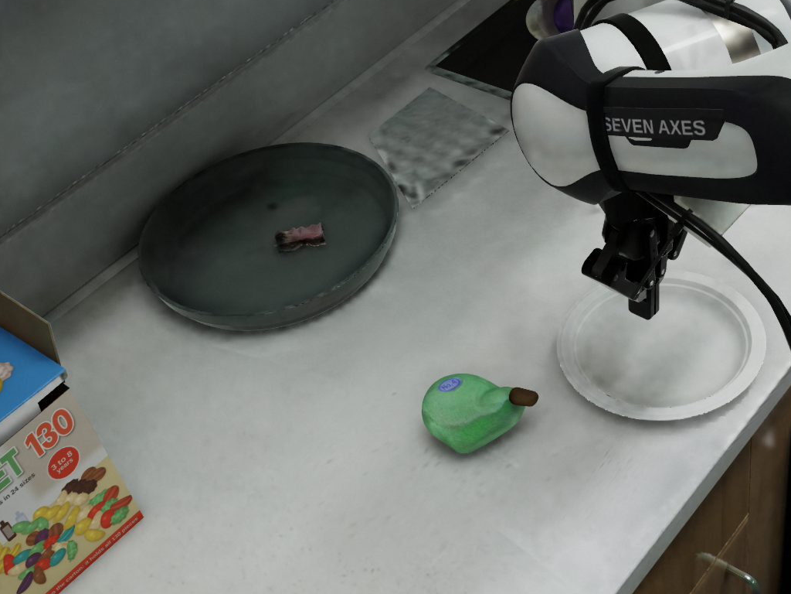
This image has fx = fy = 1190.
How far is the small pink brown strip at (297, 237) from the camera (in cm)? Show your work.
Actual size ~ 4.9 cm
Edges: (275, 243), (324, 232)
Size in pixels = sqrt((324 - 275)**2 + (243 - 232)**2) = 50 px
Distance from the camera = focal length * actual size / size in pixels = 1190 * 4.9 / 50 = 116.6 cm
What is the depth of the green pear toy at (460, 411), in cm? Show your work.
Actual size ~ 7.5 cm
Edges: (422, 401), (512, 426)
Size in pixels = sqrt((512 - 422)**2 + (426 - 401)**2) = 93 px
Distance from the camera = focal length * actual size / size in pixels = 1190 * 7.5 / 93 = 96.0 cm
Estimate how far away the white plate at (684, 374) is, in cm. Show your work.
Actual size ~ 17.5 cm
Edges: (561, 369), (763, 325)
Size in pixels = sqrt((763 - 561)**2 + (369 - 325)**2) = 207 px
Distance from the camera = focal length * actual size / size in pixels = 1190 * 17.5 / 207 = 100.6 cm
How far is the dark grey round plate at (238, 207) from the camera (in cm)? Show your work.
Actual size ~ 26.0 cm
Edges: (144, 279), (397, 194)
Size in pixels = sqrt((397 - 144)**2 + (279 - 194)**2) = 267 px
Distance from the camera = focal length * actual size / size in pixels = 1190 * 26.0 / 267 = 115.9 cm
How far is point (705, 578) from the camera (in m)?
1.09
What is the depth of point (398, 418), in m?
1.01
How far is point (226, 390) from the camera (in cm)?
106.4
